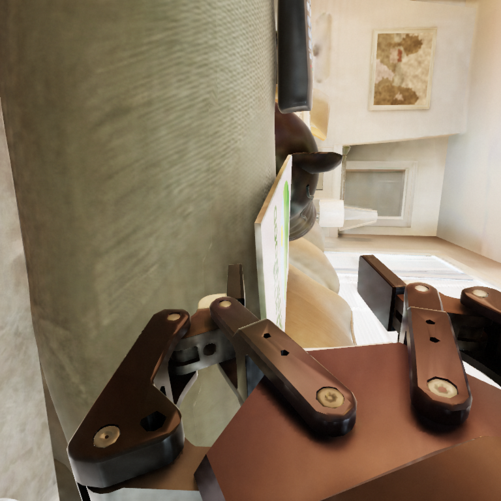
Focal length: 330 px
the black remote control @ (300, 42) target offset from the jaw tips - 2.1 cm right, 13.4 cm up, 13.5 cm forward.
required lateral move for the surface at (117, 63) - Left.
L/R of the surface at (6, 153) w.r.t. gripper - Left.
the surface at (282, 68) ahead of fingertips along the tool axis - 14.0 cm.
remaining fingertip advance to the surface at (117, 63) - 4.8 cm.
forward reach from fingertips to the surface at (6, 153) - 4.7 cm.
